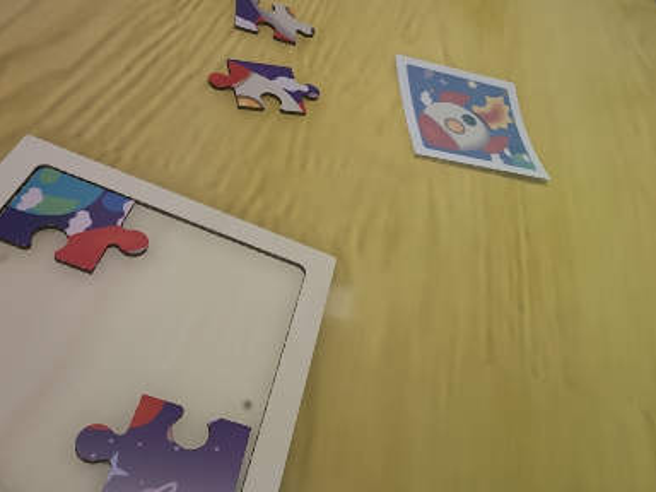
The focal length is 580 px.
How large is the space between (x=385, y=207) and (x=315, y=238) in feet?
0.13

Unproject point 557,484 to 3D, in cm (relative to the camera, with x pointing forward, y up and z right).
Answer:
(18.6, -7.8, 7.5)

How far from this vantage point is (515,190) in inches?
10.90

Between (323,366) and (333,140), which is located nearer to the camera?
(323,366)

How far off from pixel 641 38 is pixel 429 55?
0.26m

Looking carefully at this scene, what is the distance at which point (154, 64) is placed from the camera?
240 millimetres

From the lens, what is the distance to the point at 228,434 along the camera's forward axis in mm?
154

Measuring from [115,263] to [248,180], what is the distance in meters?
0.06

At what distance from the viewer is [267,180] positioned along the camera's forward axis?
223mm

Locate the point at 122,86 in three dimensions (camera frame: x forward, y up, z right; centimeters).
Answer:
(22.6, 6.2, -8.0)

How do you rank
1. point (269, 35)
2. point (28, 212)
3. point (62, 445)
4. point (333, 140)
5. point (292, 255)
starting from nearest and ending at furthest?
point (62, 445), point (28, 212), point (292, 255), point (333, 140), point (269, 35)

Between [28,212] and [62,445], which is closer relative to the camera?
[62,445]

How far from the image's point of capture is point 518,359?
0.698 feet

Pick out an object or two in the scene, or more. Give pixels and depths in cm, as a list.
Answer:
- blue rocket picture card (451, 110): 29.8 cm
- white puzzle board (228, 291): 18.3 cm

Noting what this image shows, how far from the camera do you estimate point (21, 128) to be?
19.7 cm

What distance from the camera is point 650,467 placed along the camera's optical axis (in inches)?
8.03

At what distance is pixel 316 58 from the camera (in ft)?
0.93
